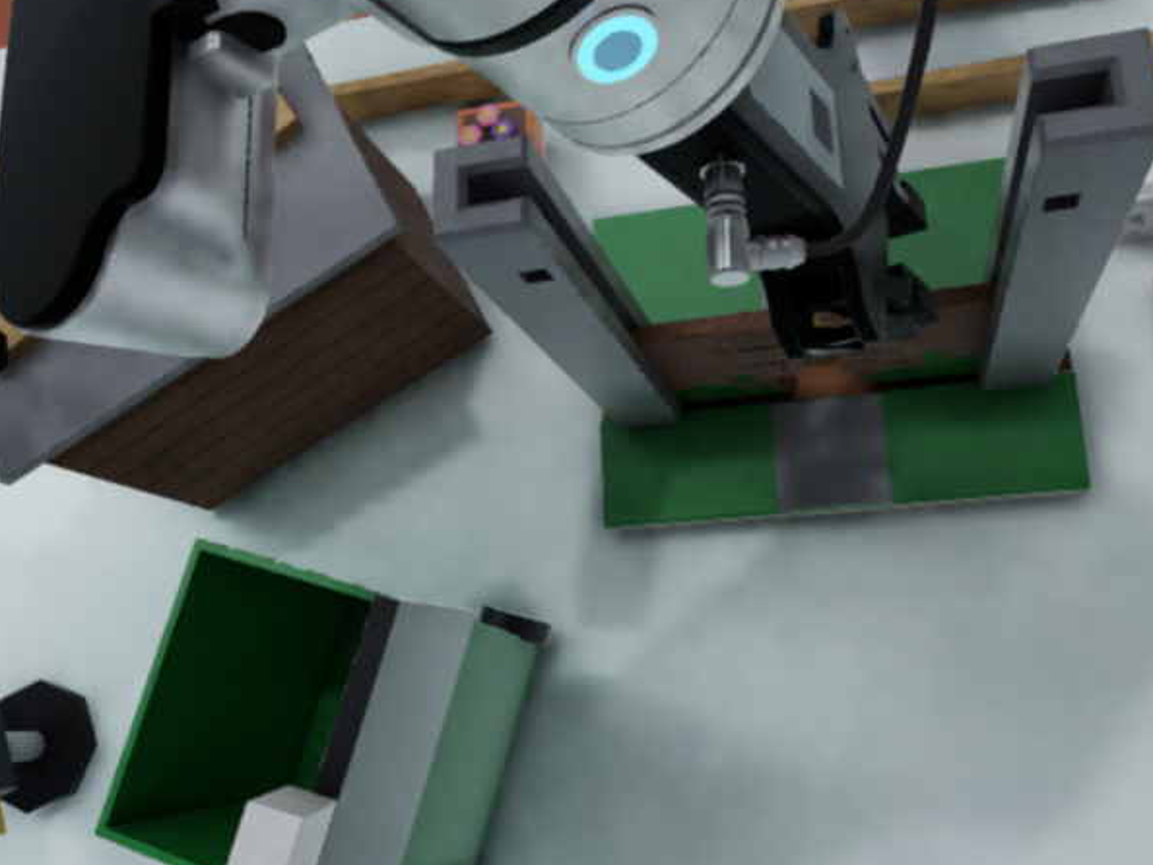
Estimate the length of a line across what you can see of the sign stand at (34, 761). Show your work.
Physical size ≈ 5.7 cm
Edges: (19, 688), (45, 808)
Size in the image = sqrt((45 - 19)^2 + (808 - 688)^2) = 123 px
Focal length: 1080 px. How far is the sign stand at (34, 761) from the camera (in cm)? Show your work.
Distance from the camera = focal length * physical size / size in the image = 1080 * 5.7 / 123 = 50.0 cm
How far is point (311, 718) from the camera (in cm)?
46.5
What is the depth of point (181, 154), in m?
0.178
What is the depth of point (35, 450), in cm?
39.5
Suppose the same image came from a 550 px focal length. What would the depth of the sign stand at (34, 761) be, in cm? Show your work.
Distance from the camera = focal length * physical size / size in the image = 550 * 5.7 / 123 = 25.5 cm
